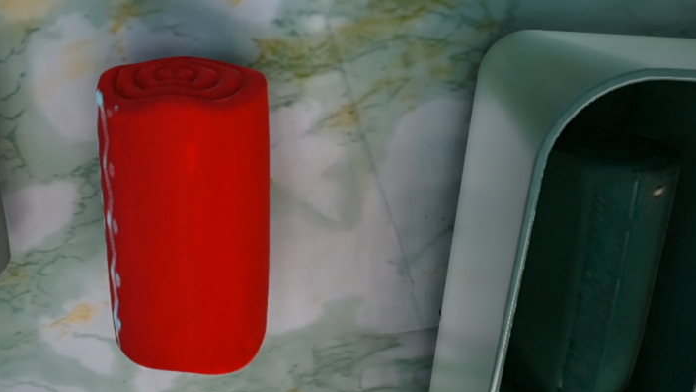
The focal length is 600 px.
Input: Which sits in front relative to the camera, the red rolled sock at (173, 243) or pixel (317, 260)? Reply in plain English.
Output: Comparing how far the red rolled sock at (173, 243) and pixel (317, 260) are from the camera, the nearer is the red rolled sock at (173, 243).
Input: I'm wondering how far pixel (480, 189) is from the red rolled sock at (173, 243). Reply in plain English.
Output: A straight line from the red rolled sock at (173, 243) to pixel (480, 189) would be 3.6 inches long.
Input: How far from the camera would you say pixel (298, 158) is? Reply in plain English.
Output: Along the camera's viewing axis, pixel (298, 158) is 8.6 inches out.
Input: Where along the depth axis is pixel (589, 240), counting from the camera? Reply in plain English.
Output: The photo places pixel (589, 240) at a depth of 6.7 inches.
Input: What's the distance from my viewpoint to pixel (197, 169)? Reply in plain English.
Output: Pixel (197, 169) appears at a camera distance of 6.4 inches.
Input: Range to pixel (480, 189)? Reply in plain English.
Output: The distance between the lens and pixel (480, 189) is 7.2 inches.
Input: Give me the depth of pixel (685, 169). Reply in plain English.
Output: Pixel (685, 169) is at a depth of 7.2 inches.
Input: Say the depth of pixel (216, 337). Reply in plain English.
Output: The distance from the camera to pixel (216, 337) is 7.2 inches.
